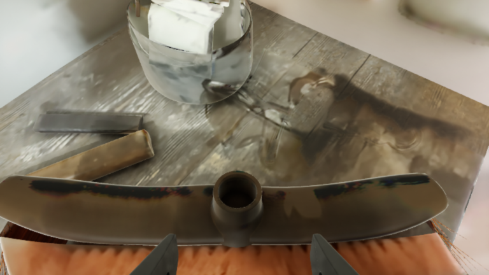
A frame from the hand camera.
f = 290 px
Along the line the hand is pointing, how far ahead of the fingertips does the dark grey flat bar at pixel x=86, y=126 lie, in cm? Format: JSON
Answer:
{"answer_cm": 24.1}
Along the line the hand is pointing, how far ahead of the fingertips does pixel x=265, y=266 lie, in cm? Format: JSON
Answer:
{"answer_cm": 5.7}
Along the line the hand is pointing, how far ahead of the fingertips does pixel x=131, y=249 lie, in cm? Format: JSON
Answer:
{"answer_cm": 5.5}
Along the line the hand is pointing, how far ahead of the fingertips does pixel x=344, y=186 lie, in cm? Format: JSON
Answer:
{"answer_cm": 9.4}
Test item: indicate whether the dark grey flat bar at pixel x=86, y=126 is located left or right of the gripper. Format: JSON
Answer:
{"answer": "left"}
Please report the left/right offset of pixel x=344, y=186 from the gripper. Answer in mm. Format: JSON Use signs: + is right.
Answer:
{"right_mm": 80}
